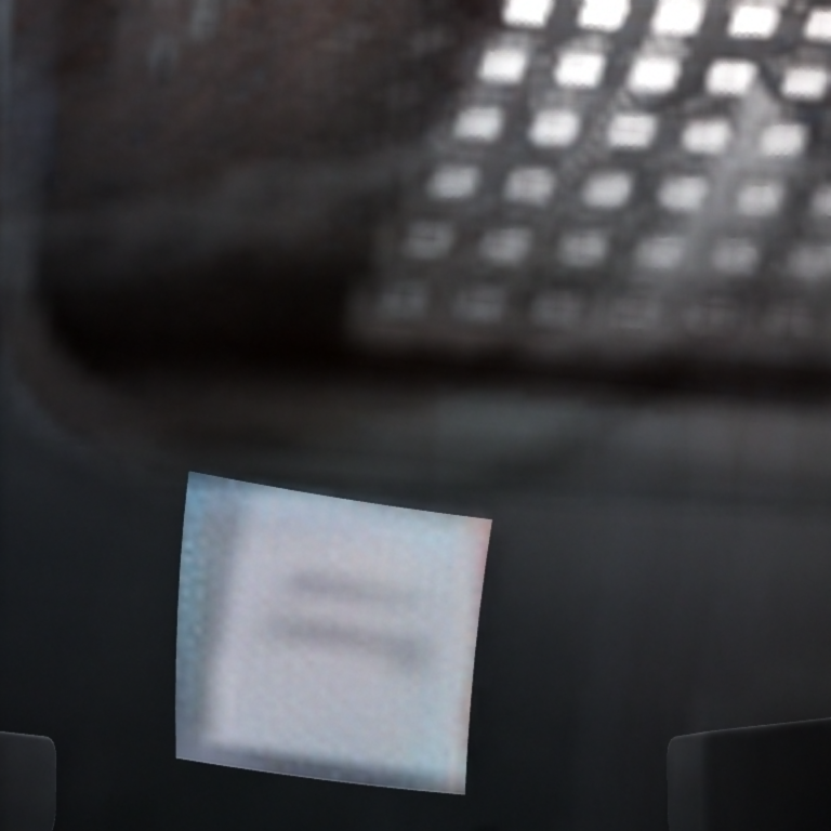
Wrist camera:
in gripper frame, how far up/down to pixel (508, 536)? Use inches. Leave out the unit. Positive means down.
-0.8
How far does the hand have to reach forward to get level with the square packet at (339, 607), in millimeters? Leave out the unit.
47
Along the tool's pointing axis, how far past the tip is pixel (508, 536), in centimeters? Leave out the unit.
5.1
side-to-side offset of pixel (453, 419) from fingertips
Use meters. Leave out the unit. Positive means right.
0.012
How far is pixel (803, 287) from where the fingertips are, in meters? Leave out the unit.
0.108
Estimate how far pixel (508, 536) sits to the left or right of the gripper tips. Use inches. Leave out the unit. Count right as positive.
0.8
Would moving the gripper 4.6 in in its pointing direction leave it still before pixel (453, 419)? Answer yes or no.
No
